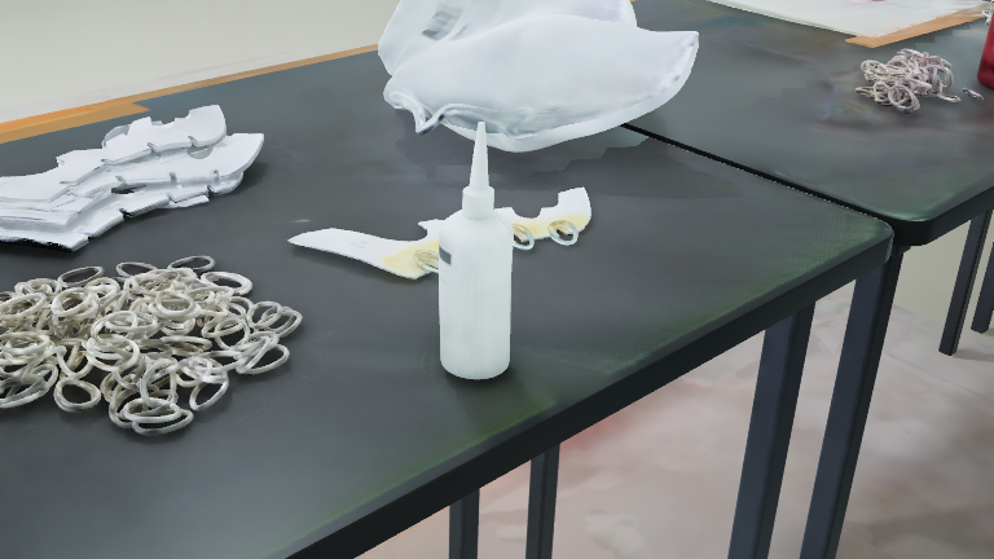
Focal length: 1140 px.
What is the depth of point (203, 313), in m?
0.656
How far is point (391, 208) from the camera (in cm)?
83.2
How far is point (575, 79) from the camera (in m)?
0.873
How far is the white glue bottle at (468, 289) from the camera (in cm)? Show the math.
True size ≈ 3.9 cm
Edge pixels: (439, 289), (511, 289)
Apparent size = 511 - 439 = 72 px
Distance = focal length × true size / apparent size = 1140 × 3.9 / 72 = 61.8 cm
